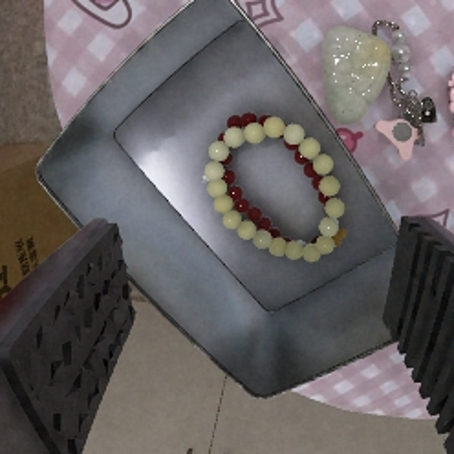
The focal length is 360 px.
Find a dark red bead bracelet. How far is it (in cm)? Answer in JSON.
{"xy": [257, 213], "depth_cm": 17.9}
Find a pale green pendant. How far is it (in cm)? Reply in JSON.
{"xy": [357, 81], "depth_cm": 14.2}
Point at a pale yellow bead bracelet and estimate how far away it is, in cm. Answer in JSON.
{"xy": [291, 134], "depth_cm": 14.9}
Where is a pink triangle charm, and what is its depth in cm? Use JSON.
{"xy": [399, 134], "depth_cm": 15.6}
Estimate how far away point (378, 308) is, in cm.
16.3
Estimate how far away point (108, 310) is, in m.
0.06
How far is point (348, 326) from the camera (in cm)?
16.7
